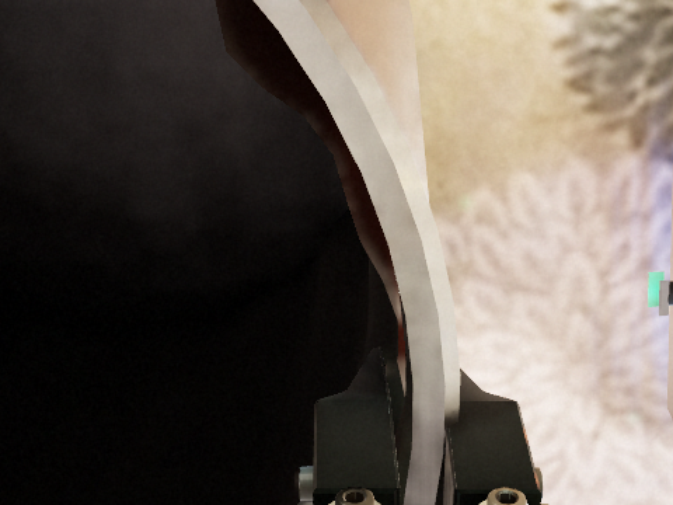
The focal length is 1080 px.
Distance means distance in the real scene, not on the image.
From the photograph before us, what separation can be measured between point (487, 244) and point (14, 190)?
95.9 centimetres

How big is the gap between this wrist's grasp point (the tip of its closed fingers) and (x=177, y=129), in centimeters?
19.9

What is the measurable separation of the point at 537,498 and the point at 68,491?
0.686 feet

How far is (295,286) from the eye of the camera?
1.314 feet

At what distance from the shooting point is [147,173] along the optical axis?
0.40 meters

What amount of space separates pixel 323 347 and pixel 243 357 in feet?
0.20

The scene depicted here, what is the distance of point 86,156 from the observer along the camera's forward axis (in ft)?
1.29

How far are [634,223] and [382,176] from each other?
3.909 feet

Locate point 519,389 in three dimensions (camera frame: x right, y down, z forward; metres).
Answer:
(0.236, 0.177, 1.384)

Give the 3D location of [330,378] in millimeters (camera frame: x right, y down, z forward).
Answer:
(-2, 35, 298)

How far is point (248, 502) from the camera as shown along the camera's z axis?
0.934 ft

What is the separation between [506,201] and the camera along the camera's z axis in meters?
1.29

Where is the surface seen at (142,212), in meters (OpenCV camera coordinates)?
(-0.072, -0.015, 0.402)

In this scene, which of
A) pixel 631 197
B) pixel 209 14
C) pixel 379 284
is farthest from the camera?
pixel 631 197

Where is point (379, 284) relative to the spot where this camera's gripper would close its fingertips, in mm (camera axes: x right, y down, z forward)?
(-5, -13, 28)

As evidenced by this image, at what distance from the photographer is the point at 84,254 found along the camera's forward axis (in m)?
0.41

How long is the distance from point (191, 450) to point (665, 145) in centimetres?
104.2

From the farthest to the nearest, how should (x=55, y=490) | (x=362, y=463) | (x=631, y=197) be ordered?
1. (x=631, y=197)
2. (x=55, y=490)
3. (x=362, y=463)

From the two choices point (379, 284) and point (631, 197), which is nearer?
point (379, 284)

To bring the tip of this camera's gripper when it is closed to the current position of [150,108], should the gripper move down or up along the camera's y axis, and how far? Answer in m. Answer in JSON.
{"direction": "up", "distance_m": 0.072}

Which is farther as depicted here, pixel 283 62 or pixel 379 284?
pixel 379 284

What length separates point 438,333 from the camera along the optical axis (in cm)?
16.3

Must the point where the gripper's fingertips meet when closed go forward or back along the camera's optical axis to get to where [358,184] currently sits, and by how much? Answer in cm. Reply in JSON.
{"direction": "back", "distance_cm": 3.9}

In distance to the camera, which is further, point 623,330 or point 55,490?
point 623,330

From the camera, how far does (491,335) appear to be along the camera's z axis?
53.43 inches

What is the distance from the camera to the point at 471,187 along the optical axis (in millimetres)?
1284

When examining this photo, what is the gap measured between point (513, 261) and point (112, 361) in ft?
3.16
